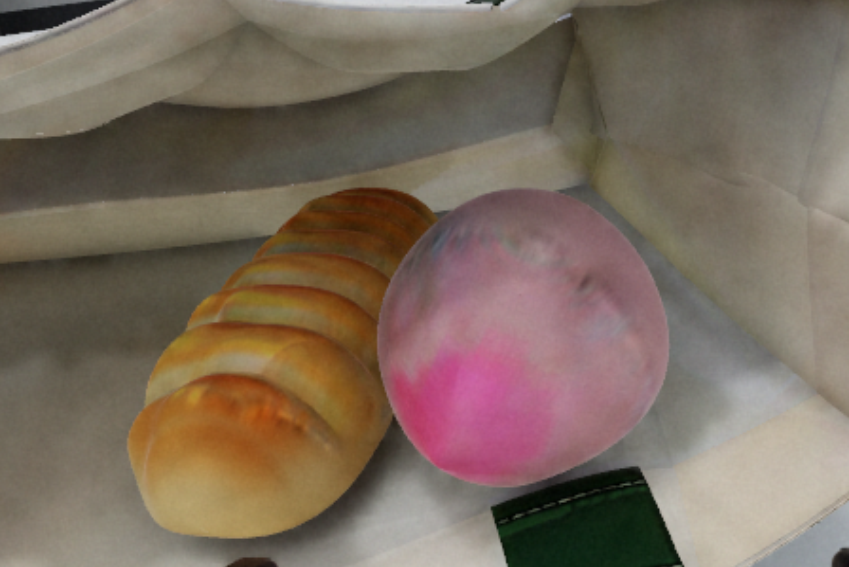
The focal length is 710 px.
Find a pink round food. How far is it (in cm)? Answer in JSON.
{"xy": [523, 292], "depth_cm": 15.5}
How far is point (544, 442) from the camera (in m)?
0.15
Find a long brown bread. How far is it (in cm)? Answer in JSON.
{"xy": [315, 291], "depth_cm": 20.7}
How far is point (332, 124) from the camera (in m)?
0.33
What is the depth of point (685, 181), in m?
0.24
